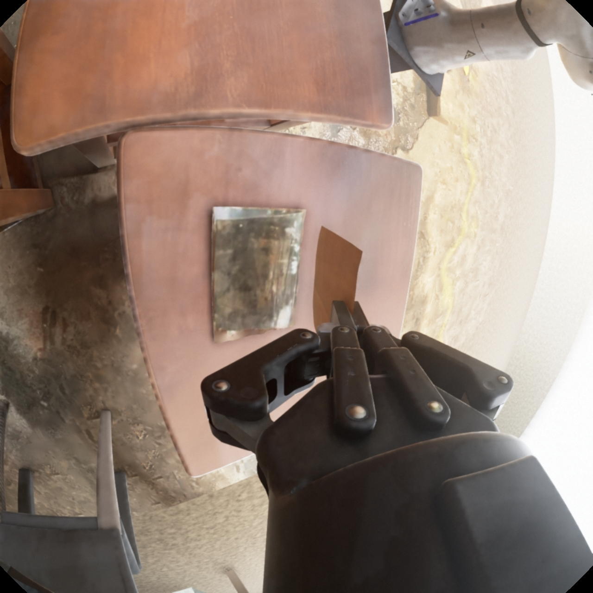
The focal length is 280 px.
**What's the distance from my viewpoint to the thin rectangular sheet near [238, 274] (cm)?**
From the look of it, the thin rectangular sheet near [238, 274] is 25 centimeters from the camera.

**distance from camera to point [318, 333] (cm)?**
Point [318, 333] sits 14 centimeters from the camera.

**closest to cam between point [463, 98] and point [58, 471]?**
When point [463, 98] and point [58, 471] are compared by distance to the camera, the closer is point [58, 471].

